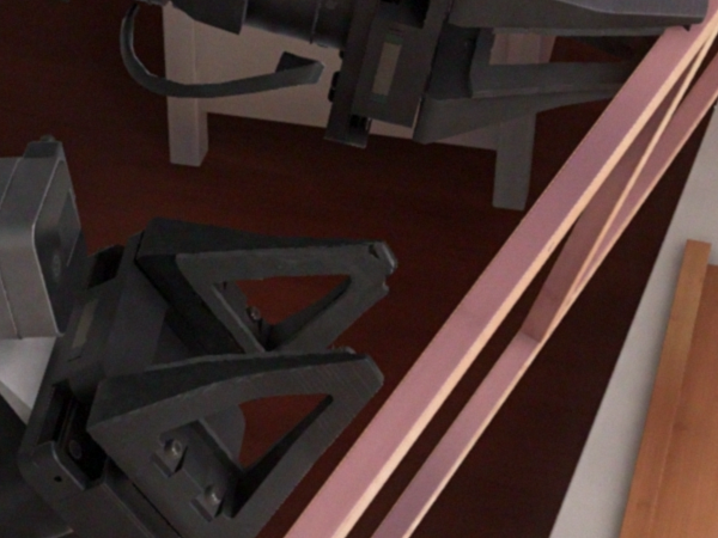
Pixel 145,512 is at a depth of 23.0 inches.
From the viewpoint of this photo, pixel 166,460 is 22.7 inches away.
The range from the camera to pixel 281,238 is 24.4 inches.
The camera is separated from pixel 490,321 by 20.1 inches.
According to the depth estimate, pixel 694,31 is 23.2 inches from the camera.
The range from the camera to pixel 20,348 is 23.7 inches.
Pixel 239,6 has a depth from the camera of 22.5 inches.
